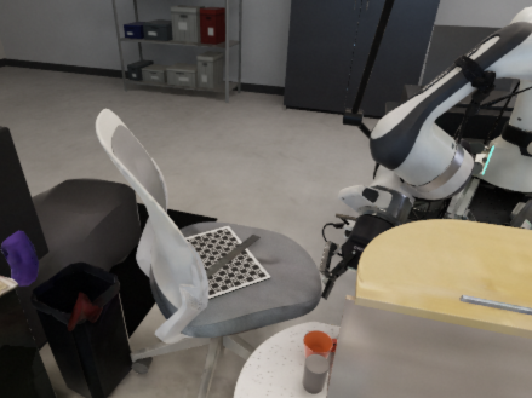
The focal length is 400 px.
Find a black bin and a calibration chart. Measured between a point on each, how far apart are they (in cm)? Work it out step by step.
Black bin: at (80, 357), depth: about 119.1 cm
Calibration chart: at (233, 277), depth: about 115.9 cm
Gap across the image: about 51.6 cm
Depth gap = 119.1 - 115.9 = 3.2 cm
Distance = sqrt(gap across the image^2 + depth gap^2) = sqrt(51.6^2 + 3.2^2) = 51.7 cm
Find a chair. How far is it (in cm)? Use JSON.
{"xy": [273, 296], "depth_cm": 111.4}
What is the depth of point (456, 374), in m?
0.341
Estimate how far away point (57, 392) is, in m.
1.357
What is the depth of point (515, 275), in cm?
35.1
